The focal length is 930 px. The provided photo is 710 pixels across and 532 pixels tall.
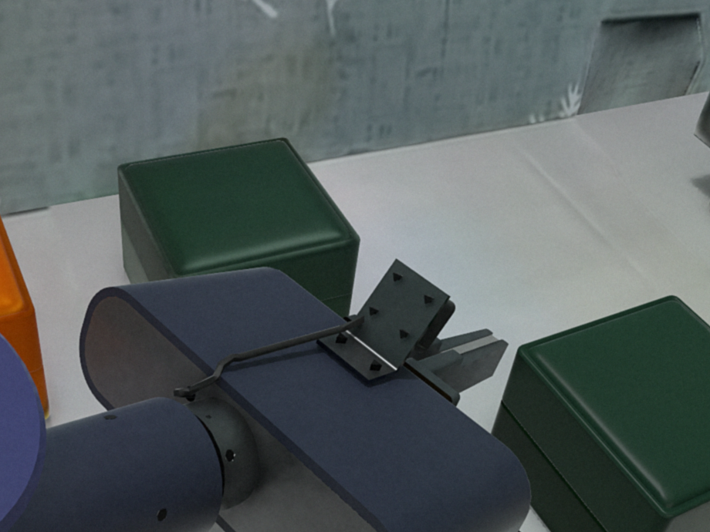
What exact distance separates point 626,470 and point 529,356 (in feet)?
0.230

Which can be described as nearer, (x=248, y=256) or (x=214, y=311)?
(x=214, y=311)

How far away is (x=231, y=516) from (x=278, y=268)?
18.1cm

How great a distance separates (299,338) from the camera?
33.6 cm

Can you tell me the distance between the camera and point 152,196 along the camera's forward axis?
491mm

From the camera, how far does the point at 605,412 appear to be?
408 millimetres

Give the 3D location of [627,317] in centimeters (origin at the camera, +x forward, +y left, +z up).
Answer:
(45.9, -13.4, -2.5)

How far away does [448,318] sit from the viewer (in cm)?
36.2

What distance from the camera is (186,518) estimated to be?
0.272 m

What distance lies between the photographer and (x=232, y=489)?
0.293 m

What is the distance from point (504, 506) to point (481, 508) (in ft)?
0.048

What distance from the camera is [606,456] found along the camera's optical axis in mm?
395

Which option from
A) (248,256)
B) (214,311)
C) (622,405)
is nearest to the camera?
(214,311)

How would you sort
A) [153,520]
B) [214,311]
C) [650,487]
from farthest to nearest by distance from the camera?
[650,487]
[214,311]
[153,520]

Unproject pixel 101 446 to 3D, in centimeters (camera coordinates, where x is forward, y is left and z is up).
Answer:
(25.8, 7.0, -5.0)

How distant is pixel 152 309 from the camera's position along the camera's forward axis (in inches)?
12.93

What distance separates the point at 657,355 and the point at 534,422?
0.218 ft

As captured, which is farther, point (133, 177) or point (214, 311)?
point (133, 177)

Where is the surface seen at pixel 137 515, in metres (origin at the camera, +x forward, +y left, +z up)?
(0.256, 0.060, -0.069)

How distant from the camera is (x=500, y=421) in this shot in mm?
464

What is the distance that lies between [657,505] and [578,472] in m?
0.046

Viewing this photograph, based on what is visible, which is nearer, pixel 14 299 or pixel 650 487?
pixel 650 487
